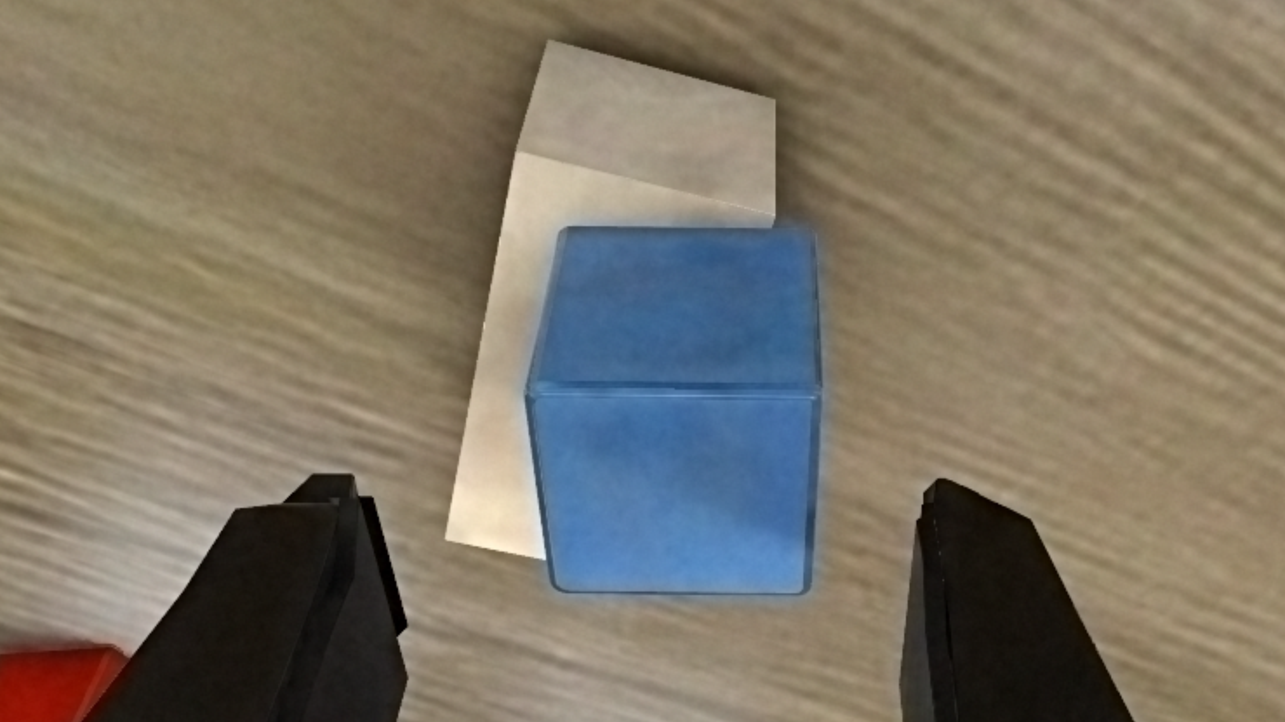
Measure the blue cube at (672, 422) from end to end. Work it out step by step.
Real size ≈ 4.1 cm
Endpoints: (671, 594), (675, 228)
Size in pixels = sqrt((675 - 671)^2 + (594 - 228)^2) = 366 px
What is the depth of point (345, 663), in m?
0.117
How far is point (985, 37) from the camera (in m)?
0.169
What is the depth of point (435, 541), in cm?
22.9
